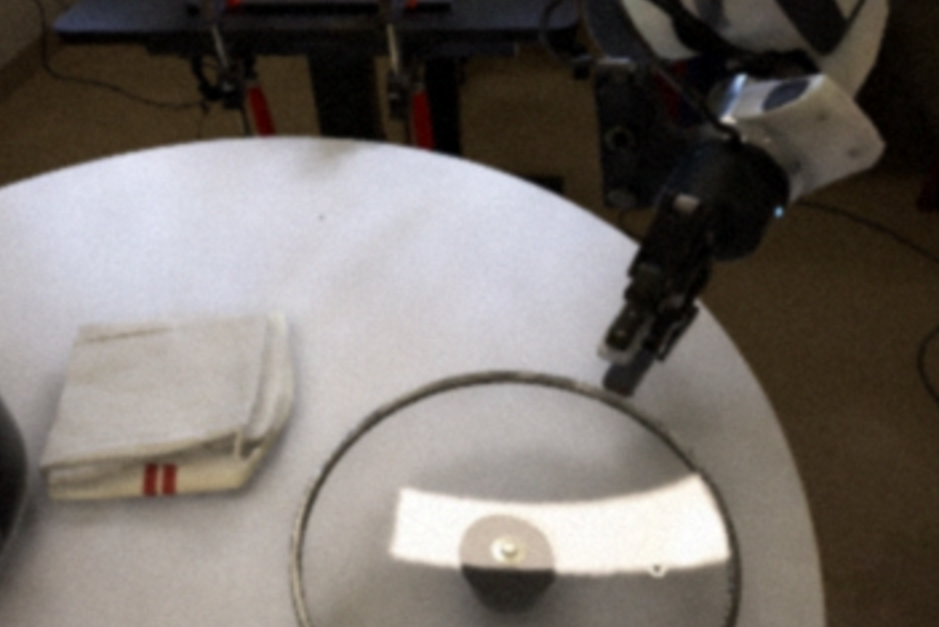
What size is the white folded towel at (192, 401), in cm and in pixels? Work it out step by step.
Real size ≈ 17.2 cm
Endpoints: (56, 410), (293, 396)
Size in pixels = √((293 - 56)² + (410 - 396)²) = 237 px
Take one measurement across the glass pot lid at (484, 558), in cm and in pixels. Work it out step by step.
Real size ≈ 24.7 cm
Endpoints: (290, 558), (741, 558)
Size in pixels = 741 - 290 = 451 px
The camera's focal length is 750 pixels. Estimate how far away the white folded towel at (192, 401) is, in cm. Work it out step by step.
Depth = focal length × real size / size in pixels = 750 × 17.2 / 237 = 54.4 cm
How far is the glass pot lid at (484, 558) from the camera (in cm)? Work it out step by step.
Depth = focal length × real size / size in pixels = 750 × 24.7 / 451 = 41.1 cm
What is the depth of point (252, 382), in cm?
54.5
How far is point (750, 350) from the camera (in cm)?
158.8
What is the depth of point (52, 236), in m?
0.74
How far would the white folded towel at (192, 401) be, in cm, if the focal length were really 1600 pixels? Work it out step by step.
Depth = focal length × real size / size in pixels = 1600 × 17.2 / 237 = 116.1 cm
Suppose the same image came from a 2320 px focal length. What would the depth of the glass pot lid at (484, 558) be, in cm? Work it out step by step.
Depth = focal length × real size / size in pixels = 2320 × 24.7 / 451 = 127.1 cm
